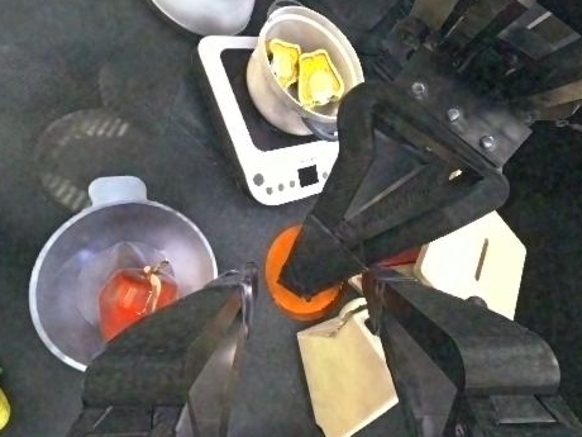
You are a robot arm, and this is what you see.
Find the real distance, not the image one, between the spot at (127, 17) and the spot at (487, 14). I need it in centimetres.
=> It comes to 37.5 centimetres.
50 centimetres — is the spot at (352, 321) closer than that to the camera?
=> Yes
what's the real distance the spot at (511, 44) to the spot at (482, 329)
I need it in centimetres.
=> Estimated: 7.5 centimetres.
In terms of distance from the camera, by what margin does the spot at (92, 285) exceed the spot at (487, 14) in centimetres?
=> The spot at (92, 285) is 21.1 centimetres farther back.
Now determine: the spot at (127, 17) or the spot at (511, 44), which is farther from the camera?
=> The spot at (127, 17) is more distant.
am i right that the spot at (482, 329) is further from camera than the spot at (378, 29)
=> No
